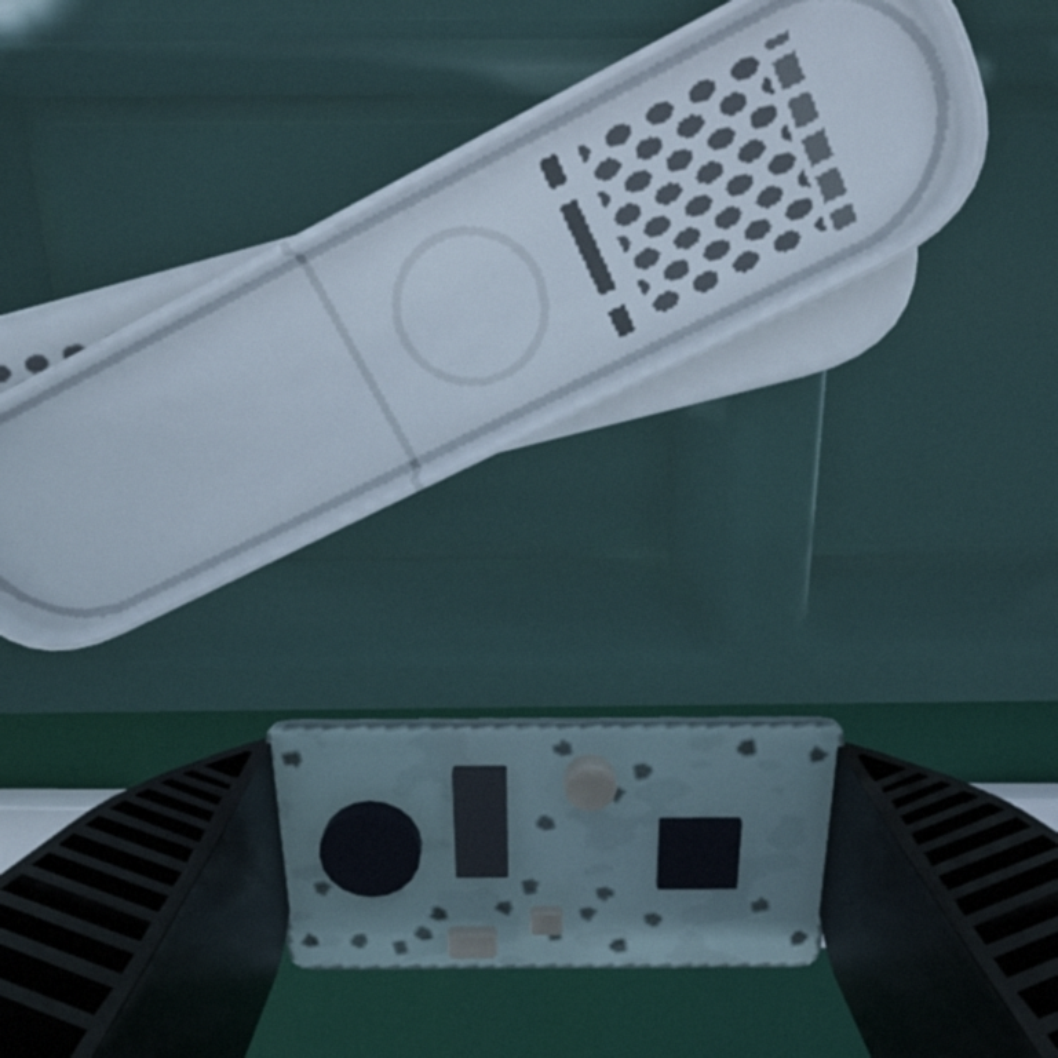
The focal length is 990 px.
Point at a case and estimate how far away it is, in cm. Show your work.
Pixel: (521, 295)
Edges: (407, 174), (533, 435)
Size in the image = sqrt((533 - 407)^2 + (435 - 174)^2) = 290 px
Physical size: about 3.7 cm
Distance = focal length * physical size / size in the image = 990 * 3.7 / 290 = 12.6 cm
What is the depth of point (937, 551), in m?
0.178
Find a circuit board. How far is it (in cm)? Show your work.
Pixel: (593, 824)
Edges: (282, 844), (826, 841)
Size in the image = sqrt((826 - 282)^2 + (844 - 841)^2) = 544 px
Physical size: about 6.4 cm
Distance = focal length * physical size / size in the image = 990 * 6.4 / 544 = 11.6 cm
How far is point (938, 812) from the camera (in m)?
0.103
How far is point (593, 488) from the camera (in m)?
0.175
